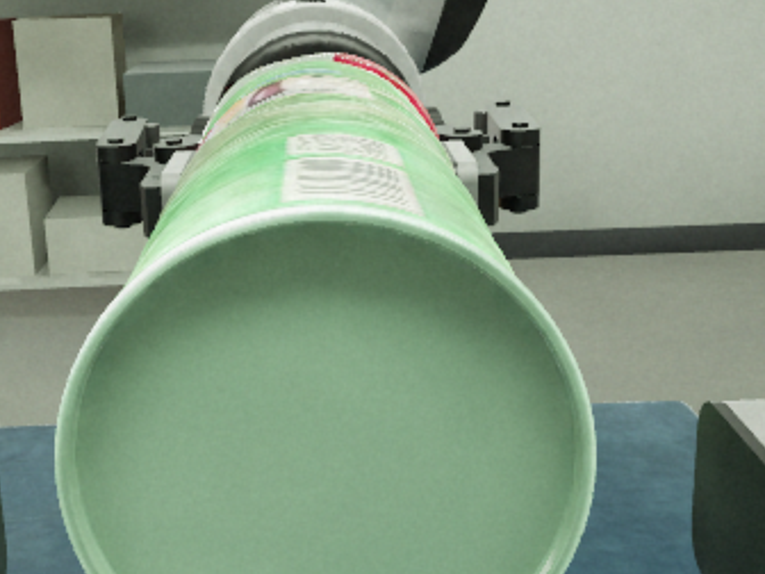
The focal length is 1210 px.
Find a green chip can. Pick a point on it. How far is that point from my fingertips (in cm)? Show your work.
Where the fingertips would meet: at (344, 467), depth ≈ 15.4 cm
Green chip can: at (379, 529), depth ≈ 16.1 cm
Forward = object depth - fingertip depth = 16.1 - 15.4 = 0.7 cm
Right of the fingertips ≈ 0.5 cm
Down from the fingertips ≈ 0.9 cm
Total distance = √(forward² + right² + down²) = √(0.7² + 0.5² + 0.9²) = 1.2 cm
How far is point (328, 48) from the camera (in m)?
0.419
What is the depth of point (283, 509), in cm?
16.0
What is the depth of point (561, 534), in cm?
16.0
